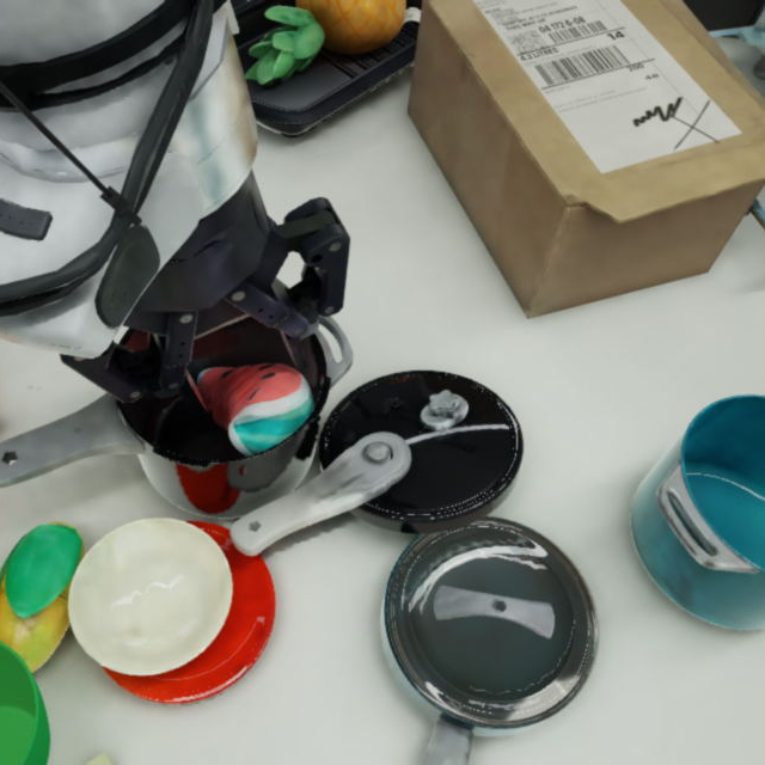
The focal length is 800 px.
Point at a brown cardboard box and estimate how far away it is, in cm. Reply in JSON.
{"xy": [567, 206], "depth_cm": 48.3}
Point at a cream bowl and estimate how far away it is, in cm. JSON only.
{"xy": [178, 601], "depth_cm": 44.0}
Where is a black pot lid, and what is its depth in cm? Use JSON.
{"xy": [430, 444], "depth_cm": 47.0}
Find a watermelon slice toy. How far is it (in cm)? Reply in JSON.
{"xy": [240, 405], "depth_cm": 43.2}
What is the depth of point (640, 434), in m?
0.529
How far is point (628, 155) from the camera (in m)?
0.502
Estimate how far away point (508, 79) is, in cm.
54.5
